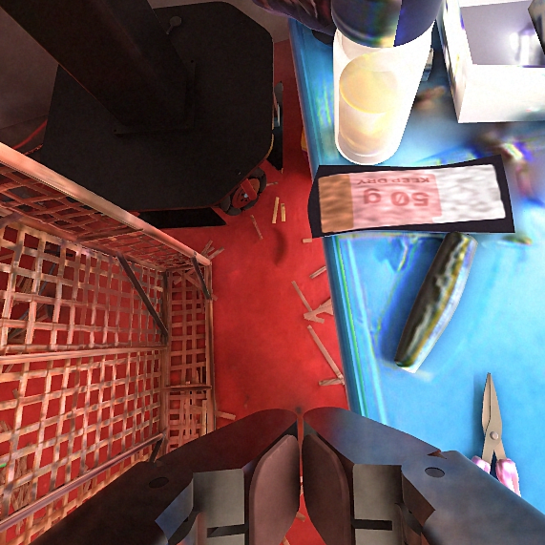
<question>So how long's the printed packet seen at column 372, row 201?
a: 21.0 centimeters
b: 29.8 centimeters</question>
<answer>a</answer>
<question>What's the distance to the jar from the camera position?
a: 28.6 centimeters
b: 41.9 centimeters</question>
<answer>a</answer>
